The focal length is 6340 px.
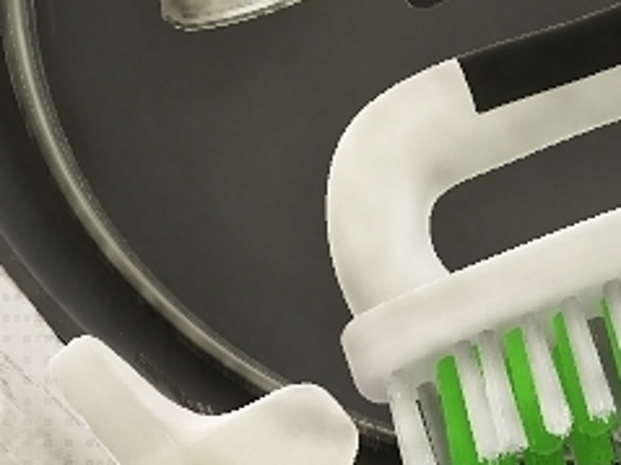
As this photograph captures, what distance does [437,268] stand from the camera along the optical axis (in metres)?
0.906

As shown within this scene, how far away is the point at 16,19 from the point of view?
3.114 feet

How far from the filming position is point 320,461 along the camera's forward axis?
73.7 cm

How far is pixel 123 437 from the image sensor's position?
0.729 metres

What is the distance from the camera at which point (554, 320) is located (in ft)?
2.962

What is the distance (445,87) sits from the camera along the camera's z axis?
91.8cm

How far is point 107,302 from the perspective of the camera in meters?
0.934

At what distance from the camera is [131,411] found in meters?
0.730

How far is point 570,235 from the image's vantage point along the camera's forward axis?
2.947 feet
